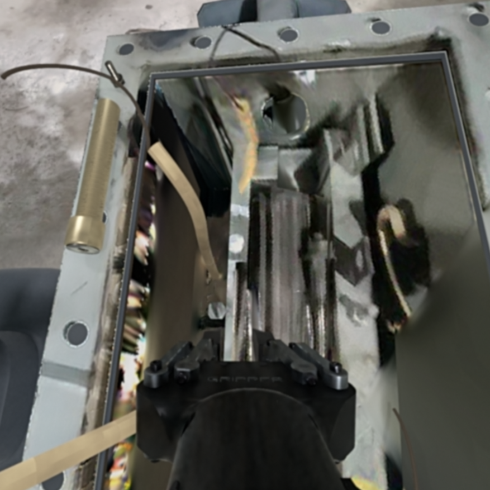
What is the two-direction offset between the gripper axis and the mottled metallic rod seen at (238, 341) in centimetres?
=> right: 0.2; down: 1.2
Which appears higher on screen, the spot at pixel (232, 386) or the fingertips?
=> the fingertips
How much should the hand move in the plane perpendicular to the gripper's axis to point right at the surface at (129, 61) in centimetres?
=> left: 9.4; up: 23.5
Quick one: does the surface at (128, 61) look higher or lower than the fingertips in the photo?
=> higher
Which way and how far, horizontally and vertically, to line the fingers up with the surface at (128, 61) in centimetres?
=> left: 9.5; up: 23.5
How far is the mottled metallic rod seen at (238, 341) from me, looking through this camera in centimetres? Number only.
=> 23.3
